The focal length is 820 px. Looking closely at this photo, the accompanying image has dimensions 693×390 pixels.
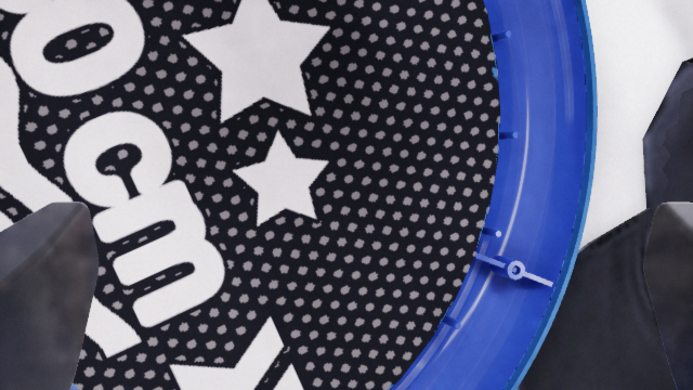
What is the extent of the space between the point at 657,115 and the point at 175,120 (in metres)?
0.170

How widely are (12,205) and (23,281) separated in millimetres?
160

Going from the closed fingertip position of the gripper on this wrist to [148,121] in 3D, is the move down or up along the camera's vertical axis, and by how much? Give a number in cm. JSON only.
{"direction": "up", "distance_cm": 2.7}

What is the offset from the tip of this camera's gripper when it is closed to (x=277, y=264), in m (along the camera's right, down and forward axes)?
(-0.024, 0.015, 0.145)

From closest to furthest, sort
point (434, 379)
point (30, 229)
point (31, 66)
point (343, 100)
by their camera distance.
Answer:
point (30, 229)
point (31, 66)
point (343, 100)
point (434, 379)

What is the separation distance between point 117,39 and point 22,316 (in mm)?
165

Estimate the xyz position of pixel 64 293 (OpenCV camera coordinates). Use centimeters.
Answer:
(-3.1, 1.1, 9.1)

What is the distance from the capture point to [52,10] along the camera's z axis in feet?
0.751

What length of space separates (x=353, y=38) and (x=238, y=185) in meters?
0.057

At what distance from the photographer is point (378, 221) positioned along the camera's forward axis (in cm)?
25.5

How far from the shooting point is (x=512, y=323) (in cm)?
28.0

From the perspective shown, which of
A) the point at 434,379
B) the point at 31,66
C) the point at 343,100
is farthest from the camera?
the point at 434,379

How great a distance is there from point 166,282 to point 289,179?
4.7cm

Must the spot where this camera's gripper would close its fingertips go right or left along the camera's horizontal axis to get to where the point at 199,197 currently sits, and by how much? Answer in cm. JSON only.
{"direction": "left", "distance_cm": 4.6}

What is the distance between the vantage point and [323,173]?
9.83 inches

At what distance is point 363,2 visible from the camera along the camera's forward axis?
250mm

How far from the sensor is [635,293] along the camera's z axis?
0.291 metres

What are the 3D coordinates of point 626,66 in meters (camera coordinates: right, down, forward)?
(0.100, -0.046, 0.293)

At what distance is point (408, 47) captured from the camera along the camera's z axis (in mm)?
254

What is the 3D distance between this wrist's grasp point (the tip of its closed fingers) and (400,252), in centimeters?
15.5

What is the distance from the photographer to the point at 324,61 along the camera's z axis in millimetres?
248

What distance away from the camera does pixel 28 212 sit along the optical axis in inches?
9.06

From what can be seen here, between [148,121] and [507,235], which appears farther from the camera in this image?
[507,235]

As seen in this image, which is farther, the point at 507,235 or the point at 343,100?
the point at 507,235

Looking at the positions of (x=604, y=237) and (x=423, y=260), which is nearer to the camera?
(x=423, y=260)

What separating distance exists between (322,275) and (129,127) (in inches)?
2.83

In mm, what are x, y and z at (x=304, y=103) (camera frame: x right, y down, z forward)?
(-13, -28, 247)
